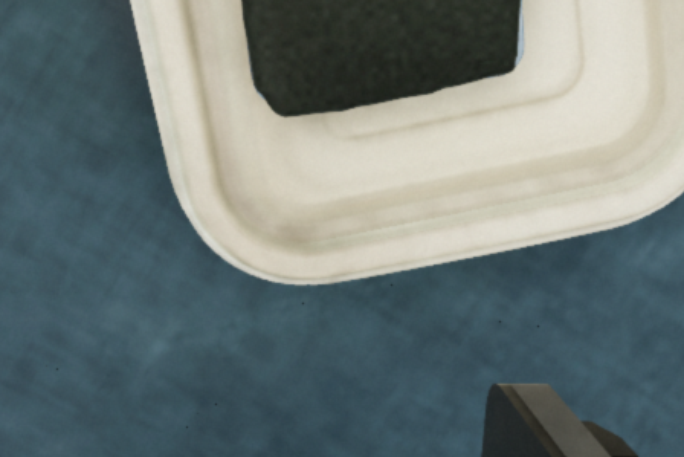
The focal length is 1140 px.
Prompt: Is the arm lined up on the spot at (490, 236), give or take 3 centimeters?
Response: no

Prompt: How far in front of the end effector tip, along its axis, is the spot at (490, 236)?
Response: The spot at (490, 236): 10.1 centimeters.

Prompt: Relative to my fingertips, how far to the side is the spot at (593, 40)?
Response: Approximately 9.2 centimeters to the right.

